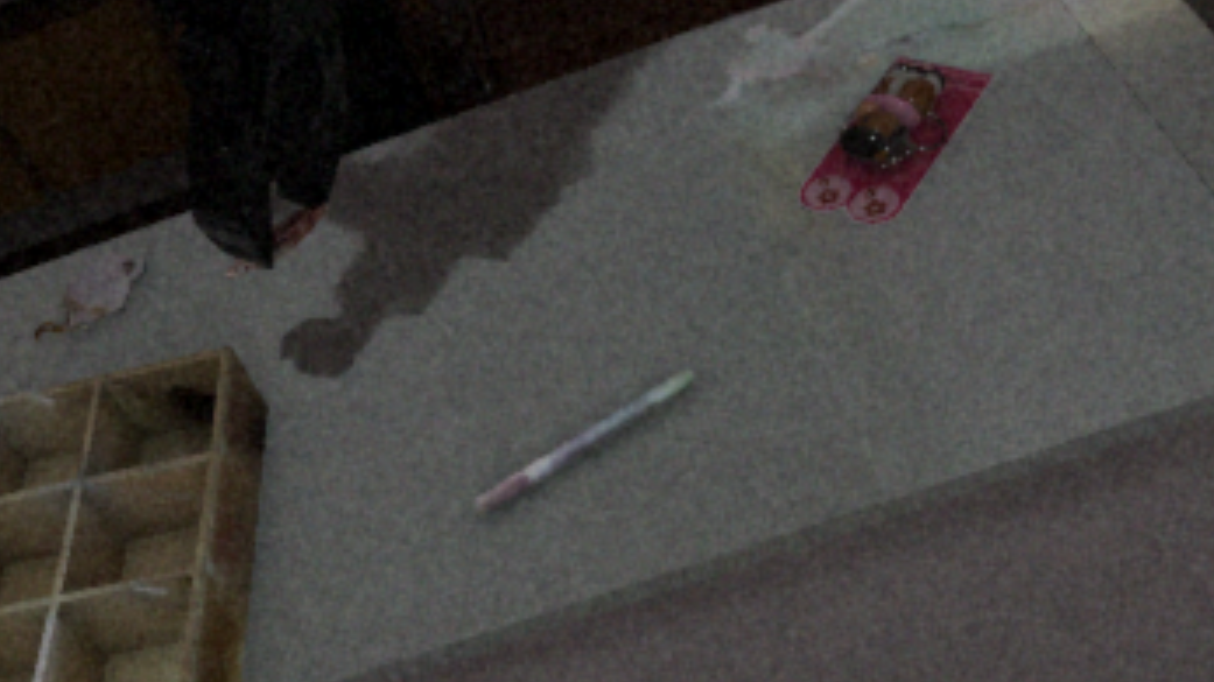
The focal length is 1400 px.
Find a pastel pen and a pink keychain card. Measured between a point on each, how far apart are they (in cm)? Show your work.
Pastel pen: pixel (579, 445), depth ≈ 68.6 cm
Pink keychain card: pixel (886, 159), depth ≈ 74.4 cm
Offset across the image ≈ 22.4 cm
Depth offset = 74.4 − 68.6 = 5.8 cm
Straight-line distance = √(offset across the image² + depth offset²) = √(22.4² + 5.8²) = 23.1 cm
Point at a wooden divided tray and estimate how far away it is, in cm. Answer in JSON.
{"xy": [54, 638], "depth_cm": 64.5}
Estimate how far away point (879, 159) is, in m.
0.743
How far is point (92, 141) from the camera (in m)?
2.456
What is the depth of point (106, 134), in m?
2.452
